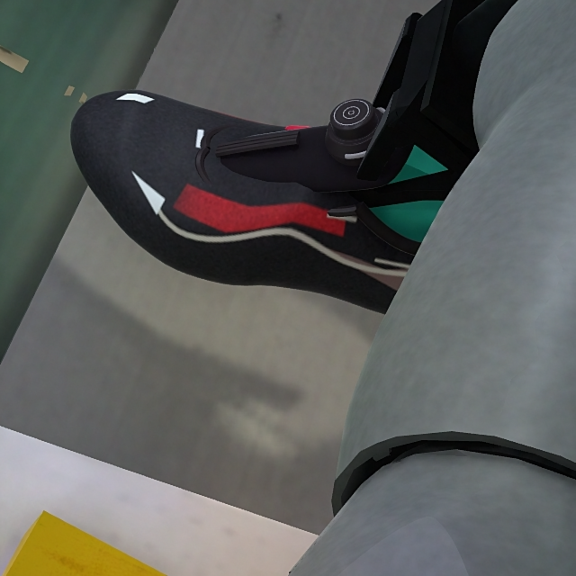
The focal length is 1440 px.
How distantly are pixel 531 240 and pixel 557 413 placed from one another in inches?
2.20

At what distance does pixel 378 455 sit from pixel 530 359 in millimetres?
45

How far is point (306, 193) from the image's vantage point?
70.9cm

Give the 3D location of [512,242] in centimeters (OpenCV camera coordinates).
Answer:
(5.9, -1.2, 37.9)

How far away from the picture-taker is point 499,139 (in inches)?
16.98

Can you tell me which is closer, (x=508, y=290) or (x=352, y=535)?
(x=352, y=535)

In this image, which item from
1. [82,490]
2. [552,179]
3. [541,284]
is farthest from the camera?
[82,490]

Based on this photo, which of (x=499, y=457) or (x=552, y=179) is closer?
(x=499, y=457)

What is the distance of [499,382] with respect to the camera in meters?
0.347

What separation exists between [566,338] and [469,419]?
3.2cm

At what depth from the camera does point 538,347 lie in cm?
35.0

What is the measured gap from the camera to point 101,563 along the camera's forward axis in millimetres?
647

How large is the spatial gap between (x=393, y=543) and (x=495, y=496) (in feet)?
0.108

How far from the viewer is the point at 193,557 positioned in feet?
2.262

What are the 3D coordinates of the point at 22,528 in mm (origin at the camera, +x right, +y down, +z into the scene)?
(-122, 110, 660)

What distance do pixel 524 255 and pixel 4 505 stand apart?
0.363 m

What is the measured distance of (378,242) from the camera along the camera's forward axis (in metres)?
0.726

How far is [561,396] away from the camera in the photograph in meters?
0.343

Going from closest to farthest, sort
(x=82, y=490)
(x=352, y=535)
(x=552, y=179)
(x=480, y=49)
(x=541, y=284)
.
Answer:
1. (x=352, y=535)
2. (x=541, y=284)
3. (x=552, y=179)
4. (x=480, y=49)
5. (x=82, y=490)

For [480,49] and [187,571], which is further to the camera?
[187,571]

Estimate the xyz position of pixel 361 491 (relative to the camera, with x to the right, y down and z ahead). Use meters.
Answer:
(0.018, 0.050, 0.354)

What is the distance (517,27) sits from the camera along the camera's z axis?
0.505 meters
